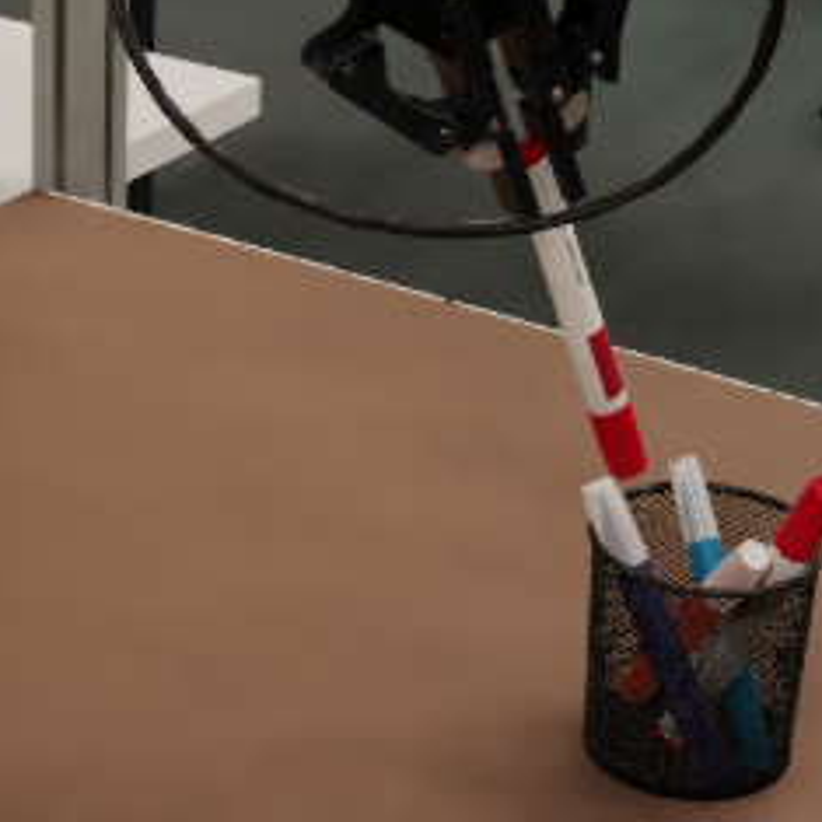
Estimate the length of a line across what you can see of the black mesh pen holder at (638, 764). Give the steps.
True size ~ 8.4 cm
Opposite edges: (588, 627), (804, 665)
Size in pixels = sqrt((804 - 588)**2 + (665 - 627)**2) = 219 px
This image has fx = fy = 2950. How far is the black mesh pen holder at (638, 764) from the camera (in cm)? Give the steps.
Distance from the camera = focal length * true size / size in pixels = 2950 * 8.4 / 219 = 113.2 cm
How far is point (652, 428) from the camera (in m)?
1.439
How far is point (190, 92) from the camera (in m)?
1.895
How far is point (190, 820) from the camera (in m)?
1.115
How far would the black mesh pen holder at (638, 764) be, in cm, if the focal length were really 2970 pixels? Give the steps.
Distance from the camera = focal length * true size / size in pixels = 2970 * 8.4 / 219 = 113.9 cm
